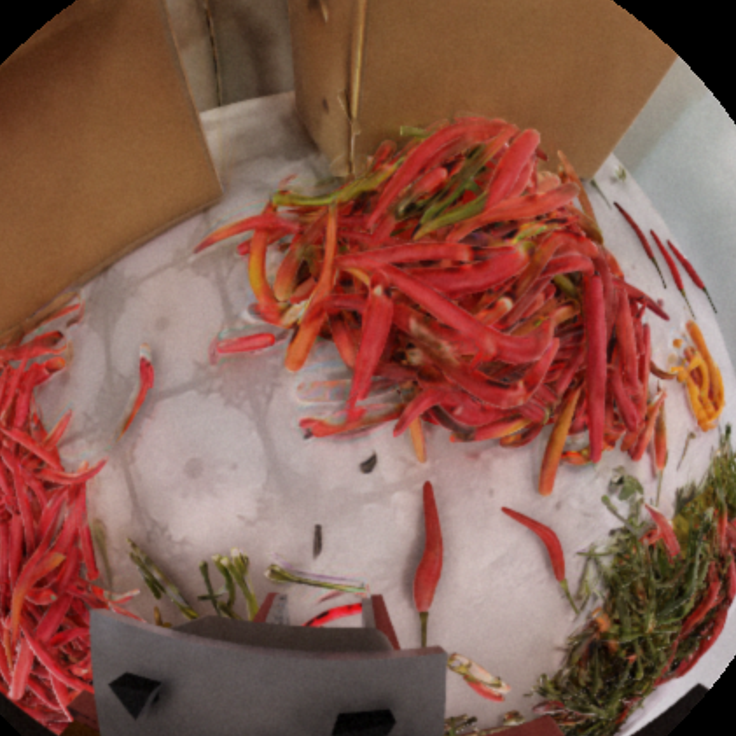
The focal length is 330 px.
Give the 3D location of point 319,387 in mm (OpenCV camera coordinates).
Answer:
(-23, 9, 150)

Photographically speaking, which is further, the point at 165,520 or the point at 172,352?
the point at 172,352

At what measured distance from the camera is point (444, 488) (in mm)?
150

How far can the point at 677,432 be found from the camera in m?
0.173

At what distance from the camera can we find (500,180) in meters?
0.108

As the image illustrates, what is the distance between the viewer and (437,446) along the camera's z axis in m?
0.156

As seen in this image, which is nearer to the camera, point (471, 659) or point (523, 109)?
point (471, 659)

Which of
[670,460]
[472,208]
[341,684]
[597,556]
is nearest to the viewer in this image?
[341,684]

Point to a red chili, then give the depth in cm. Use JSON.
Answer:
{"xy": [425, 595], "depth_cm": 12.2}

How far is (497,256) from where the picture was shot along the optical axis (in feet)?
0.379

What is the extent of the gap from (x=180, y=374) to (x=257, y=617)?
129 mm

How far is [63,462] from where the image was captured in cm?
13.1

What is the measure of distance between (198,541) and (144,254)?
0.611 feet

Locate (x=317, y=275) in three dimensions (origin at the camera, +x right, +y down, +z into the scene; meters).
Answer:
(-0.025, -0.046, 0.156)

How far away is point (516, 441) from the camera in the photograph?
0.153 metres

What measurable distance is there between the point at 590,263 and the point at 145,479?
0.837 ft

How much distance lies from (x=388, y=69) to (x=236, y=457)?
0.687ft

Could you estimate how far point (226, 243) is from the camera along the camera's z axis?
0.599ft
